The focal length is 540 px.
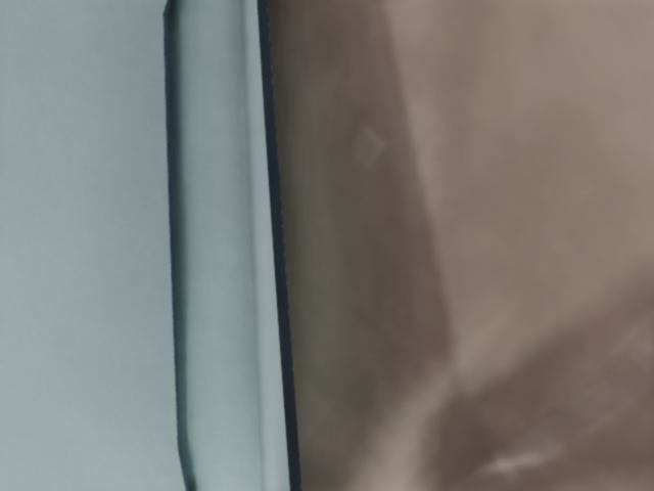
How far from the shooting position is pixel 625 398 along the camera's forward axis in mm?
77

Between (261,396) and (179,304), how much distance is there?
0.024 m

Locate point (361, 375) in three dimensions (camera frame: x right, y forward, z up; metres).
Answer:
(0.006, 0.096, -0.023)

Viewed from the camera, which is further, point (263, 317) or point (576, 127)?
point (263, 317)

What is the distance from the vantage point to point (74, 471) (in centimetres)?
14.1

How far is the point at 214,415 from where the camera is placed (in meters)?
0.115

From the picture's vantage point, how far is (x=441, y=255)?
0.081 m

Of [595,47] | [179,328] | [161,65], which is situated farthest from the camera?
[179,328]

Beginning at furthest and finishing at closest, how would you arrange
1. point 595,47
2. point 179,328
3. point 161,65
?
1. point 179,328
2. point 161,65
3. point 595,47

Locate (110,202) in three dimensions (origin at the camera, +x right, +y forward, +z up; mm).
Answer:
(-41, 102, 8)

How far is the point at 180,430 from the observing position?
0.122 meters

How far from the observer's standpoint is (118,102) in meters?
0.093

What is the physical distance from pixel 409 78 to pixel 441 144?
10 millimetres

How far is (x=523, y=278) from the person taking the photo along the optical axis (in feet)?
0.254

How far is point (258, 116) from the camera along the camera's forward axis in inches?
2.98

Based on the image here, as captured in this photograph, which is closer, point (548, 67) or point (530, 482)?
point (548, 67)

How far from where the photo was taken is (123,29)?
87 millimetres

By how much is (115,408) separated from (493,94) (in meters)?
0.105

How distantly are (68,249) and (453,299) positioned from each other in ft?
0.258

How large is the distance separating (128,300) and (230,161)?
3.9 cm

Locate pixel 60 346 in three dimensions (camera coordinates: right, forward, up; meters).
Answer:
(-0.062, 0.125, -0.023)

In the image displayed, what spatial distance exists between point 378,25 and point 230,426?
8.4 centimetres

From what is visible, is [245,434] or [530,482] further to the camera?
[245,434]
